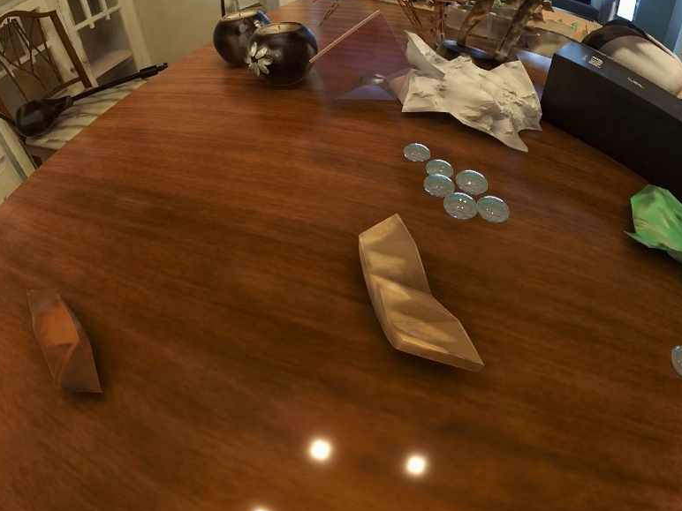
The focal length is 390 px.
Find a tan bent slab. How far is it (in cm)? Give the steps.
Position in the image: (399, 284)
Edges: (380, 324), (431, 295)
Size in the image = sqrt((431 - 380)**2 + (324 - 295)**2) = 59 px
Physical size ~ 2.6 cm
Depth = focal length * physical size / size in the image = 390 * 2.6 / 59 = 17.2 cm
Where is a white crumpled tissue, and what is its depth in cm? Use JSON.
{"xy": [440, 81], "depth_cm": 26.1}
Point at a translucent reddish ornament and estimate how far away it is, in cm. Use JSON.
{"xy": [367, 58], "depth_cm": 25.5}
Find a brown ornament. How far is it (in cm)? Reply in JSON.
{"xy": [451, 50], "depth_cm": 29.7}
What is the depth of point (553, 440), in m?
0.133
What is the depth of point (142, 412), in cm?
15.1
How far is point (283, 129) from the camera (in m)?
0.270
